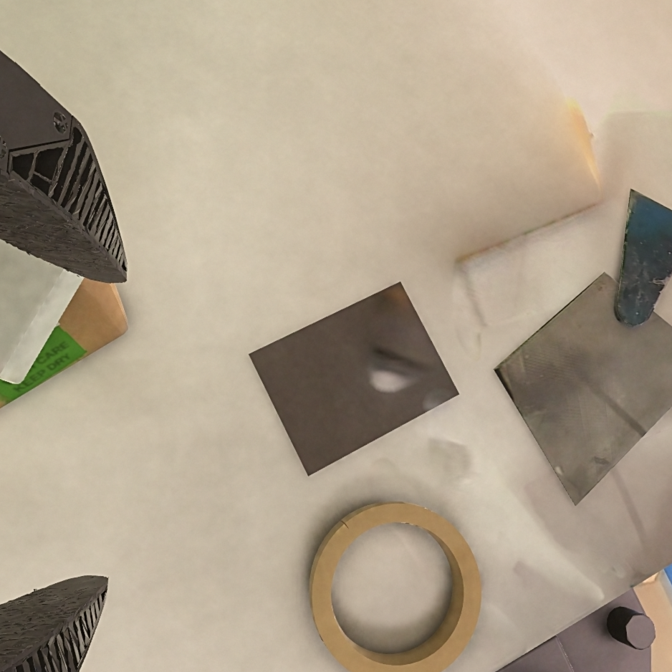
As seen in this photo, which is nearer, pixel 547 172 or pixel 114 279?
pixel 114 279

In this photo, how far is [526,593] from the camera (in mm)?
318

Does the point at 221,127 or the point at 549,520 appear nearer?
the point at 549,520

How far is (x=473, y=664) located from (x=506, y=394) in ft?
0.539

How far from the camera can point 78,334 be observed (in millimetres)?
307

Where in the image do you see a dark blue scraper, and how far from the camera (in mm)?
[663,249], 388 mm

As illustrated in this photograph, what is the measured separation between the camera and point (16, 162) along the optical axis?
0.124 meters

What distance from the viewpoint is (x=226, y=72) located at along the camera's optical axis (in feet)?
1.249

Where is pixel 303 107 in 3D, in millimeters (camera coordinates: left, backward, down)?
(22, -382, -153)

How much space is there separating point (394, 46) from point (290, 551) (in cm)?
34.9

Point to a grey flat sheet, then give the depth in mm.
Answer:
(589, 408), 352 mm

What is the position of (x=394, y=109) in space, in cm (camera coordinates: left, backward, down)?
(-4.1, -39.1, -15.6)

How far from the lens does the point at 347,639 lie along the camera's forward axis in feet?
0.938

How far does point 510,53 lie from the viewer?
16.34 inches

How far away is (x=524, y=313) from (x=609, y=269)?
7.4cm

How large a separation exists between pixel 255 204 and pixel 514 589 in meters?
0.290

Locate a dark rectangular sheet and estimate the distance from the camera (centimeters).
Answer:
(348, 354), 34.1 centimeters

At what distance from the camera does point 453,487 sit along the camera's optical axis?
0.329 m

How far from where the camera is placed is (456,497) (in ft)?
1.076

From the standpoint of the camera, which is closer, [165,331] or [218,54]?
[165,331]
